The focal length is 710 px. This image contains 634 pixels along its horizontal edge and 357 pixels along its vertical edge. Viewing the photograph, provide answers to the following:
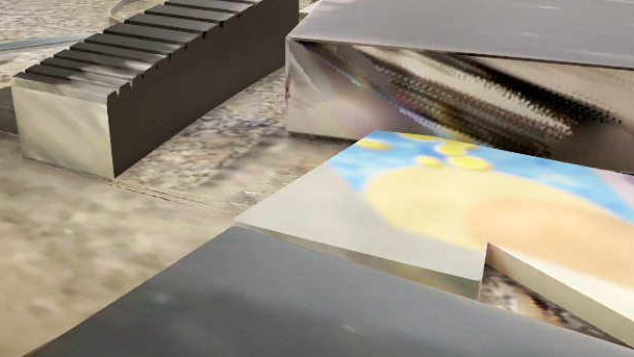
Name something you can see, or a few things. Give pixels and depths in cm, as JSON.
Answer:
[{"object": "dark grooved steel block", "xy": [184, 64], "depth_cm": 38.2}]

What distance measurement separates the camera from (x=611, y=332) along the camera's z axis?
23.0 cm

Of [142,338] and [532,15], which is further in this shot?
[532,15]

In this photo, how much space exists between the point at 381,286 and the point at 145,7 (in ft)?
1.794

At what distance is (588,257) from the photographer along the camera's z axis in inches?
10.15

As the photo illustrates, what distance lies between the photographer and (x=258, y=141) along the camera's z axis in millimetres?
382

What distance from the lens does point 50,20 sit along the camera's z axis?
640mm

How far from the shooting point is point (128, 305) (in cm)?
21.8

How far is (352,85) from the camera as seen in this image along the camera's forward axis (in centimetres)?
36.5

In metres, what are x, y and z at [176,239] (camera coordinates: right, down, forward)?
(-0.056, 0.024, 0.282)

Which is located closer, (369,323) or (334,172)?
(369,323)

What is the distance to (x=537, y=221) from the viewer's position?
28.3 cm

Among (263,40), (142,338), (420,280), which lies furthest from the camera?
(263,40)

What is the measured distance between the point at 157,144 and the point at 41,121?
0.058 metres

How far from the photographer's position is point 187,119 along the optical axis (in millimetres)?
394

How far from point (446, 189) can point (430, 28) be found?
0.121 meters

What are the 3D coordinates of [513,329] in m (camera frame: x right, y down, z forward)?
(0.059, 0.045, 0.213)

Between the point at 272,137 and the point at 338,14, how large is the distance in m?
0.089
